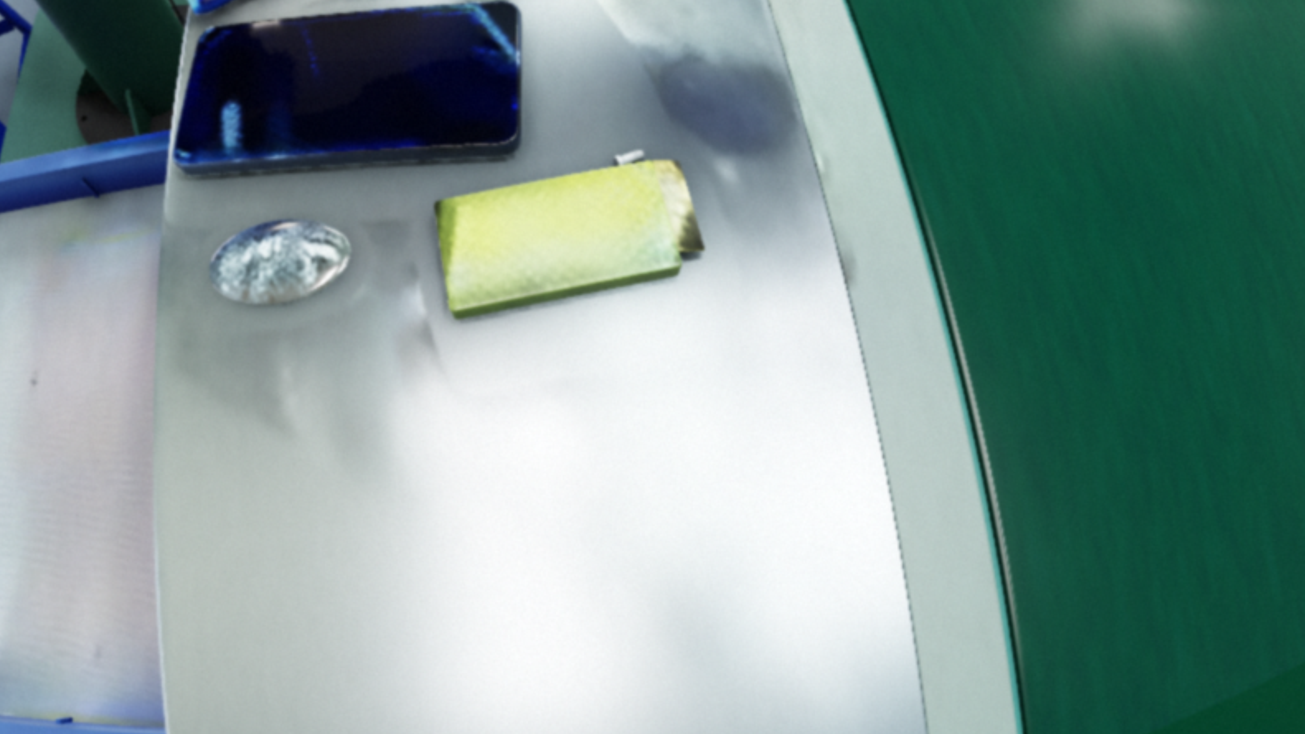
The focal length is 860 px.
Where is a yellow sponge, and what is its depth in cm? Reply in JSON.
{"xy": [532, 266], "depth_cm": 36.4}
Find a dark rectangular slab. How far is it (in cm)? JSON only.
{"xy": [269, 117], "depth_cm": 39.4}
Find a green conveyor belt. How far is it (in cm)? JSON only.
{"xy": [1158, 409], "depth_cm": 35.2}
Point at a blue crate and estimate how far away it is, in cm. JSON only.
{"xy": [122, 160], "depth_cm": 60.0}
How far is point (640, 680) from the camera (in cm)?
31.5
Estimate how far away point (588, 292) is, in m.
0.370
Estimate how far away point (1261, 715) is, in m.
0.294
